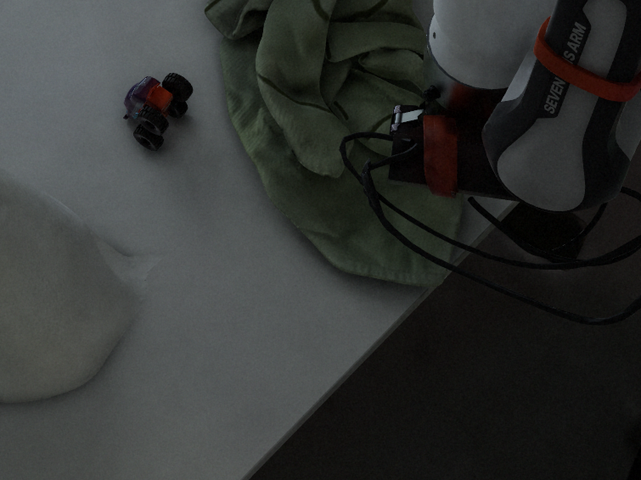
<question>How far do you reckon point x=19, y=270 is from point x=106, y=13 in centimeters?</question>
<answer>~36.5cm</answer>
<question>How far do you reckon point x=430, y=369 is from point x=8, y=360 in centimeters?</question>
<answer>~93.8cm</answer>
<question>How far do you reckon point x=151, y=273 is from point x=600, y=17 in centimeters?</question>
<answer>~55.7cm</answer>
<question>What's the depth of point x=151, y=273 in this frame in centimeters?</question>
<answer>Looks like 124.8cm.</answer>
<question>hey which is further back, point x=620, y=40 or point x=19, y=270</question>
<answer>It would be point x=19, y=270.</answer>
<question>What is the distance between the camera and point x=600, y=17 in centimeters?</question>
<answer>Point x=600, y=17 sits about 81.3cm away.</answer>
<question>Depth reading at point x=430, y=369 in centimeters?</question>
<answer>Looks like 199.6cm.</answer>
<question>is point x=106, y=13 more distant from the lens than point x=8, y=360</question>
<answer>Yep</answer>
